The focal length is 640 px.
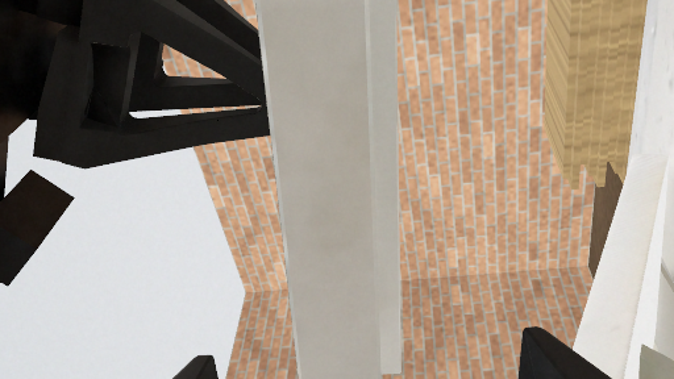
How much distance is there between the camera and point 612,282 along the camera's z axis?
0.808 feet

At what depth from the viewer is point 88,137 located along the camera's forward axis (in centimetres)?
21.1

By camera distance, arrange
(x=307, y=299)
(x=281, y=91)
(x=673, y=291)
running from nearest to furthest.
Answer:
(x=281, y=91)
(x=307, y=299)
(x=673, y=291)

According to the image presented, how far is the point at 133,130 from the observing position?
21.8 centimetres

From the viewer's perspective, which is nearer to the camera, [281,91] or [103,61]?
[281,91]

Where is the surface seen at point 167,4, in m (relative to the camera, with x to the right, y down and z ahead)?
(-0.053, -0.058, 0.202)

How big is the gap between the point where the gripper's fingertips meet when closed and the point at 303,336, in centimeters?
2.6

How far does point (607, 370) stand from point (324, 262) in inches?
4.90

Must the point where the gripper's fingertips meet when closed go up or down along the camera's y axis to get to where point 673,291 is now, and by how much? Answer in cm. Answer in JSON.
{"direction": "down", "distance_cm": 2.6}

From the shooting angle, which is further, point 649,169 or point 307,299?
point 649,169

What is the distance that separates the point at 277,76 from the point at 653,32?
0.32 meters

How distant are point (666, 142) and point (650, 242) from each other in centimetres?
11.4

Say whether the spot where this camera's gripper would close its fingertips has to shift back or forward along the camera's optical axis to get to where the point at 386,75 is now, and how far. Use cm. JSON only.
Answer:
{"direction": "forward", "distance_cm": 11.2}

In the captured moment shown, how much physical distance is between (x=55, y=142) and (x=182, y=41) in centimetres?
5.4

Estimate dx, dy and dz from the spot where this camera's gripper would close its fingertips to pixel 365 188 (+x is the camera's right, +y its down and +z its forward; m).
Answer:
(0.000, -0.032, 0.006)

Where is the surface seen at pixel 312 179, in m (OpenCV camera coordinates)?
(-0.004, -0.002, 0.118)

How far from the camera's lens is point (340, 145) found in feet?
0.38

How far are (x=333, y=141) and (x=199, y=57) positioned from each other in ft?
0.36

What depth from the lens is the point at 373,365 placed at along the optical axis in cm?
14.0

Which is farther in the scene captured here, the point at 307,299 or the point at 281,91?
the point at 307,299

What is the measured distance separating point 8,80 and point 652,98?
13.12 inches

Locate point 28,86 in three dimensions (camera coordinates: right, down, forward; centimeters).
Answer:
(-11.0, -3.7, 22.9)

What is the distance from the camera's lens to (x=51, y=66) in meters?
0.20

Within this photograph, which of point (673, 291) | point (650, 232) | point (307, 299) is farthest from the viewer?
point (673, 291)

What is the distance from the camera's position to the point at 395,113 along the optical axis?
9.12 inches

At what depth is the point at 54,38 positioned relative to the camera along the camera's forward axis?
0.800 feet

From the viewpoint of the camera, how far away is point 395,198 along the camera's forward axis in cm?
24.8
